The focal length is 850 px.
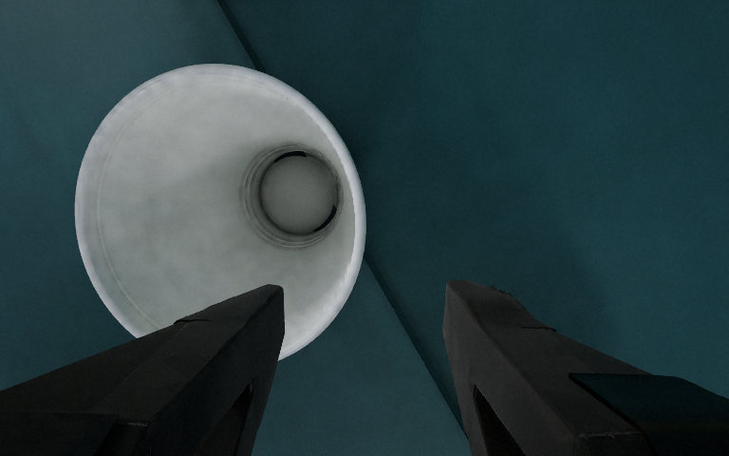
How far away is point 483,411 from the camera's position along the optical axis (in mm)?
142

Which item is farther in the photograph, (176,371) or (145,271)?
(145,271)

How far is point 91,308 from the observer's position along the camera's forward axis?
0.322 m

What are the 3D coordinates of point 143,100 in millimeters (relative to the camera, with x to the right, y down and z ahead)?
(-59, -34, 226)

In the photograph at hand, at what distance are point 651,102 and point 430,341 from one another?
10.8 centimetres

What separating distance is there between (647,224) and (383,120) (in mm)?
94

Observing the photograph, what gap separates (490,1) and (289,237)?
104 mm

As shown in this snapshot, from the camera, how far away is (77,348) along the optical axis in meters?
0.326

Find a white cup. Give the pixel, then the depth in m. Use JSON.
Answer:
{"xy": [214, 206], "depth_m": 0.283}

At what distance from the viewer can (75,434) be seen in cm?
8.9

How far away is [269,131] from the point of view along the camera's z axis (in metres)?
0.276

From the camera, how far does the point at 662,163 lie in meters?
0.273

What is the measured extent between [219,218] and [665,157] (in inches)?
5.77

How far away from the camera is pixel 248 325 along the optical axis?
13.7 cm

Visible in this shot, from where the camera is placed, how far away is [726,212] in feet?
0.889

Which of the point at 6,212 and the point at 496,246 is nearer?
the point at 496,246

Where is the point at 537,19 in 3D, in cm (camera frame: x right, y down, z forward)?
(5.6, -6.7, 27.5)

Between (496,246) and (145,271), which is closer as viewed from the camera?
(145,271)
